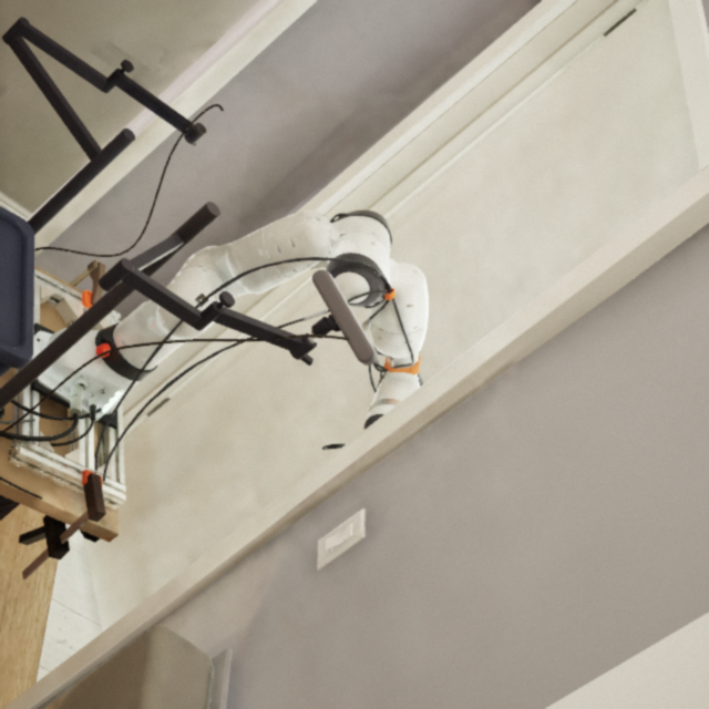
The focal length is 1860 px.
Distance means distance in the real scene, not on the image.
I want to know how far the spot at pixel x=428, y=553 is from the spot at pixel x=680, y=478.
about 0.55 m
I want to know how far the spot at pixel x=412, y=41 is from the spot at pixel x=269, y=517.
about 1.14 m
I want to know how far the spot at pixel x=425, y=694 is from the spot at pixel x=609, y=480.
about 0.44 m
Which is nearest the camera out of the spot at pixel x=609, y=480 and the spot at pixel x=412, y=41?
the spot at pixel x=609, y=480
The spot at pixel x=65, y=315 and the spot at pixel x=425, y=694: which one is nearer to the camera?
the spot at pixel x=425, y=694
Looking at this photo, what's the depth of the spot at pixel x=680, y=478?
about 2.75 m
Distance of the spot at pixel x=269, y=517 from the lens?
about 3.55 m
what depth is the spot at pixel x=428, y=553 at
about 3.14 m
